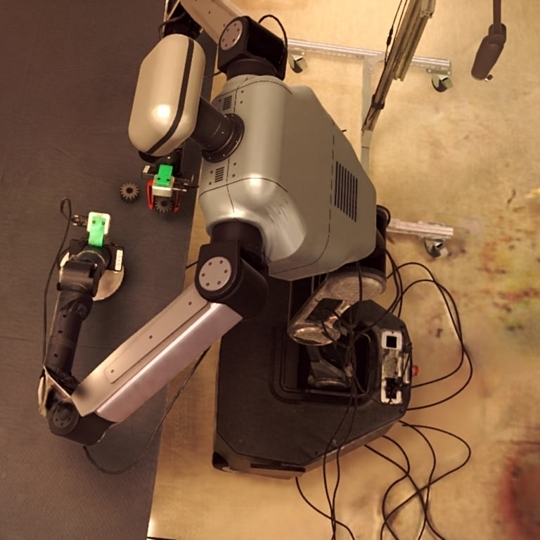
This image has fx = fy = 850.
- Out of the silver planetary gear at (162, 211) and pixel (532, 259), which one is the farther away?
= pixel (532, 259)
- Depth estimate for pixel (490, 78), please. Answer in meters.
= 2.56
- Which has the lower depth value, pixel (93, 221) or pixel (432, 196)?
= pixel (93, 221)
- How far is pixel (164, 292) from me, looking through this camera (meters)?
= 1.85
- Pick the farther one: pixel (155, 98) or pixel (136, 284).
= pixel (136, 284)
